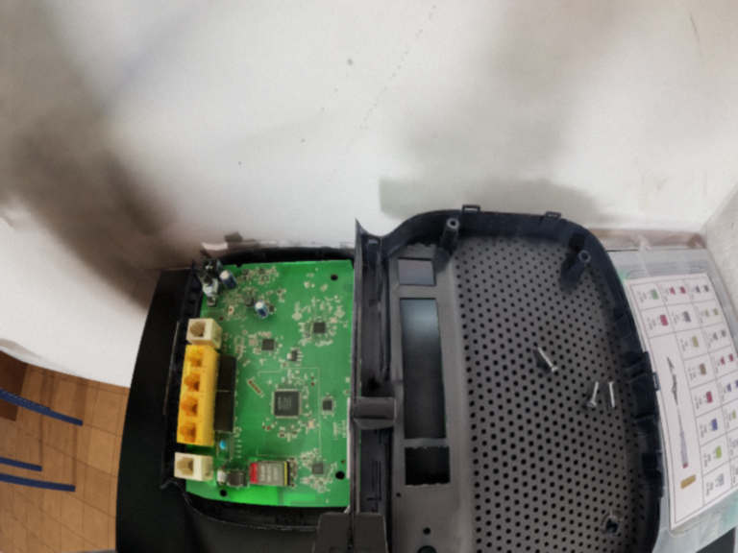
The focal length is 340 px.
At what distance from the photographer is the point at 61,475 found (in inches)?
30.99

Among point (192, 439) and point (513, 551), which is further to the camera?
point (192, 439)

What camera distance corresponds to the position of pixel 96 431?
2.915ft

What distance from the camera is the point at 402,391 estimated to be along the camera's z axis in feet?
0.393

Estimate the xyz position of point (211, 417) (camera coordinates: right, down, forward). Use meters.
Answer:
(-0.087, 0.078, 0.164)

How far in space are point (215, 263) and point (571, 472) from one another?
0.221 m

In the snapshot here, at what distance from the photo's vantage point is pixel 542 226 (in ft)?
0.486

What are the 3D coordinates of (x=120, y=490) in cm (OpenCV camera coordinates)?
(-17.7, 15.3, 16.3)

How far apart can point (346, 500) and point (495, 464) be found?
85 mm

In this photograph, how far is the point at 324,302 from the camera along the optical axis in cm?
20.6

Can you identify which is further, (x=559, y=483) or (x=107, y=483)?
(x=107, y=483)

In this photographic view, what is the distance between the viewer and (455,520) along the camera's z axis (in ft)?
0.309

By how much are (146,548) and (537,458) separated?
24.5 cm

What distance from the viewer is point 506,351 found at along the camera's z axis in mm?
132

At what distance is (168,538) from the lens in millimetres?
147

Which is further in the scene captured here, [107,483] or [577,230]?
[107,483]

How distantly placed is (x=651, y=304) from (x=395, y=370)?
165 millimetres

